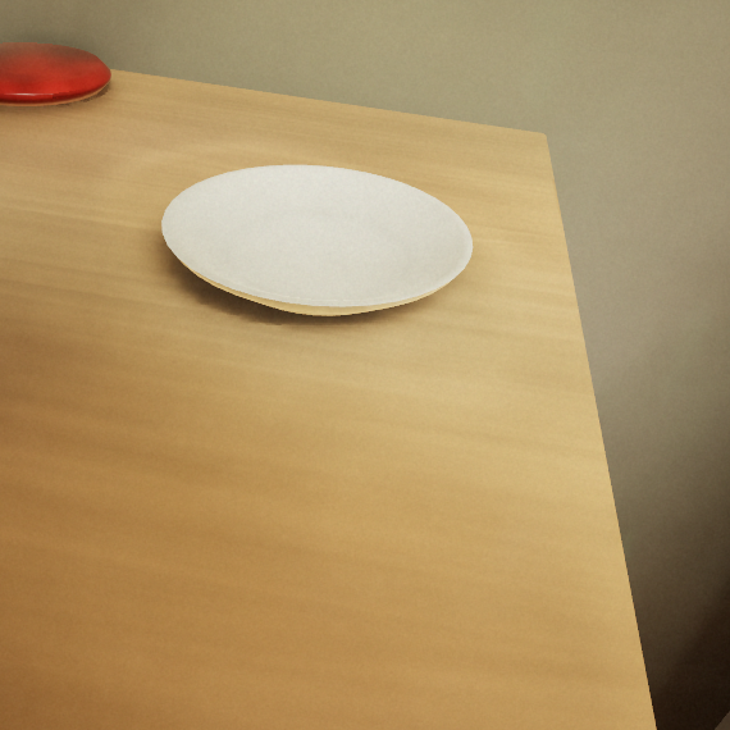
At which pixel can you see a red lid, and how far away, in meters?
(80, 74), 0.320 meters

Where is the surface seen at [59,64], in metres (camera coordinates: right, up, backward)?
(-0.144, 0.142, -0.329)

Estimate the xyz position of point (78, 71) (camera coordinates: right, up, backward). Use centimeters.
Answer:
(-13.3, 13.7, -32.4)

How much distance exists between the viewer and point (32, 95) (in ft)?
1.00

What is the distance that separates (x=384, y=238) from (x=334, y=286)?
37 millimetres

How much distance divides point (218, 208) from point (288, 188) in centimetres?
2.9

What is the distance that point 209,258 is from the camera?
20.3 centimetres

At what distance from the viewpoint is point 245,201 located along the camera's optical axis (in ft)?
0.77

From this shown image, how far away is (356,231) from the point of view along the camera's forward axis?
0.774 ft

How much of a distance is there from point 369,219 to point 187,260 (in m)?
0.07

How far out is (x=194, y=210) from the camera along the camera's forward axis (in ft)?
0.72

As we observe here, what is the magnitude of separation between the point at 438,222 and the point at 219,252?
0.234ft

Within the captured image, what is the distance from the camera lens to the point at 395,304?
0.18m

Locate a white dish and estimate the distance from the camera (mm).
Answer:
[310,249], 224 mm

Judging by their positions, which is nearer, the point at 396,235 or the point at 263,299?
the point at 263,299

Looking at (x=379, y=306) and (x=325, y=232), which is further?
(x=325, y=232)

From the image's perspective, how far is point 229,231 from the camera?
225mm

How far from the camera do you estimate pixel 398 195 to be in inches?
9.56

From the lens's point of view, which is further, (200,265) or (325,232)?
(325,232)
